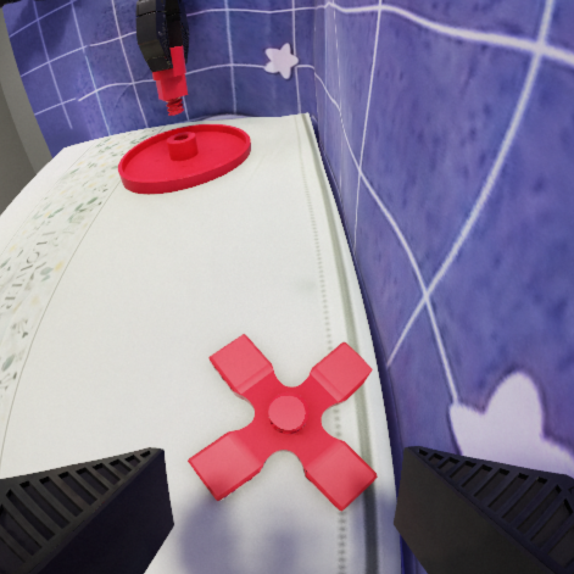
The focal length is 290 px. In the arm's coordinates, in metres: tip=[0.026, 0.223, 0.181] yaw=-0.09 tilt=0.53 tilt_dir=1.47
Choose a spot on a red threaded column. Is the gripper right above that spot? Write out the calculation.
Red threaded column: at (174, 77)
Spot straight below the gripper: (280, 486)
Gap right in the image ≈ -0.127 m
Gap up in the image ≈ 0.374 m
Image right, in the arm's axes = (cos(yaw), sin(yaw)) = (cos(-0.09), sin(-0.09)) = (0.996, -0.090)
Image up, in the arm's axes = (-sin(yaw), cos(yaw)) = (0.090, 0.996)
Move = gap right × image right + gap up × image up = -0.127 × (0.996, -0.090) + 0.374 × (0.090, 0.996) = (-0.093, 0.384) m
Target = tip + move = (0.026, 0.223) + (-0.093, 0.384) = (-0.067, 0.607) m
Length of the move = √((-0.093)² + 0.384²) = 0.395 m
Lined up (within 0.02 m)? 0.395 ≥ 0.02, so no
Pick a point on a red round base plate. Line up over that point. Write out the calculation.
Red round base plate: at (212, 143)
Spot straight below the gripper: (280, 486)
Gap right in the image ≈ -0.102 m
Gap up in the image ≈ 0.429 m
Image right, in the arm's axes = (cos(yaw), sin(yaw)) = (cos(-0.09), sin(-0.09)) = (0.996, -0.090)
Image up, in the arm's axes = (-sin(yaw), cos(yaw)) = (0.090, 0.996)
Move = gap right × image right + gap up × image up = -0.102 × (0.996, -0.090) + 0.429 × (0.090, 0.996) = (-0.063, 0.436) m
Target = tip + move = (0.026, 0.223) + (-0.063, 0.436) = (-0.037, 0.659) m
Length of the move = √((-0.063)² + 0.436²) = 0.441 m
Already lined up (within 0.02 m)? 0.441 ≥ 0.02, so no
